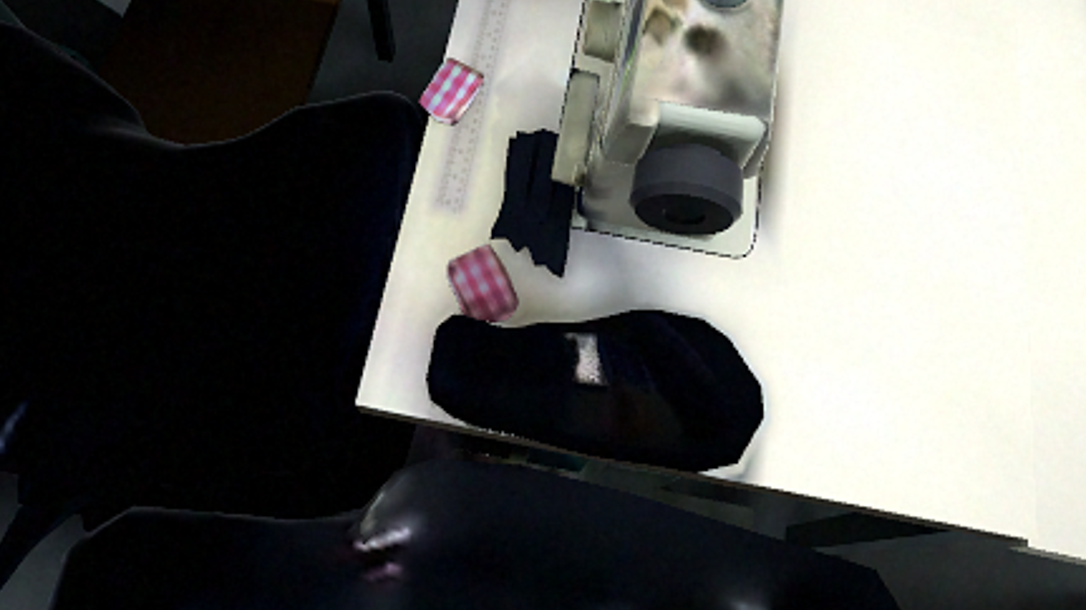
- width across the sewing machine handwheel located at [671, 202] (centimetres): 7.1
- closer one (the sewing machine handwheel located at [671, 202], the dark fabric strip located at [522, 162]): sewing machine handwheel
